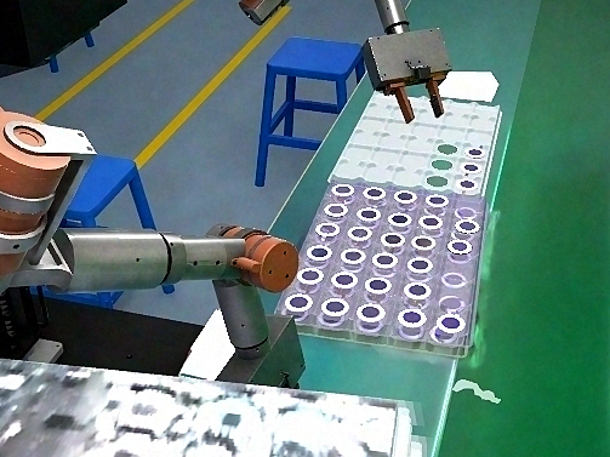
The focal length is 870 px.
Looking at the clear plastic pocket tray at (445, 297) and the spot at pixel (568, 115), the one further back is the spot at pixel (568, 115).
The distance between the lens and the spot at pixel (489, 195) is 1.7 meters.
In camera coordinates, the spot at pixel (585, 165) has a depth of 1.8 meters.
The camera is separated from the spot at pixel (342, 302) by 1.3 meters.
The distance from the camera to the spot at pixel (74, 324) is 1.9 meters.
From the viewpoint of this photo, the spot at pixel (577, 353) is 1.3 meters away.
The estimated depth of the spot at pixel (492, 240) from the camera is 1.5 meters.
